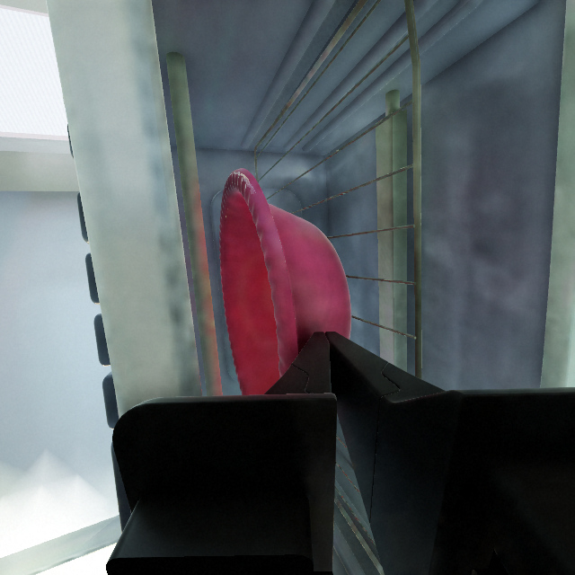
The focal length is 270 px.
how much further forward from the jaw tips to point (241, 126)
(Unit: cm) Answer: 14.1
Distance and direction, both horizontal and vertical, from the gripper's aim to point (241, 126) in cm? Count right and down as positive. Answer: -5.1, -11.3
Up-down offset from the TCP line to point (232, 137), per the wrist camera in cm? Positive means down. Answer: -10.9
Determine if the end effector, advanced 7 centimeters along its pointing direction, would still be short of point (232, 137). Answer yes or no. Answer: yes
how much to move the arm left or right and up or down so it lines up with point (434, 43)
(Unit: cm) Use signs: + is right and down. Answer: 6.1, -13.3
Is the gripper going to be short of point (434, 43) even after moving 3 centimeters in the direction it points? Answer yes or no. Answer: yes
